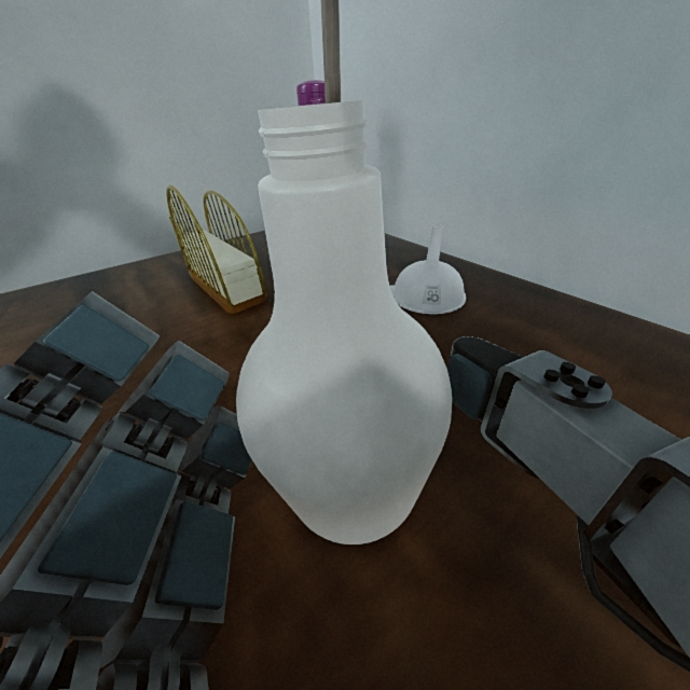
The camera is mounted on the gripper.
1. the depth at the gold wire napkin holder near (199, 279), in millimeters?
372 mm
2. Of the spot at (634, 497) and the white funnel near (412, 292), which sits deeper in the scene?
The white funnel near (412, 292)
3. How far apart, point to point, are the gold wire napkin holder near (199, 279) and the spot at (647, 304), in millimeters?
489 mm
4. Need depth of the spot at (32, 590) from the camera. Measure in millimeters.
66 mm
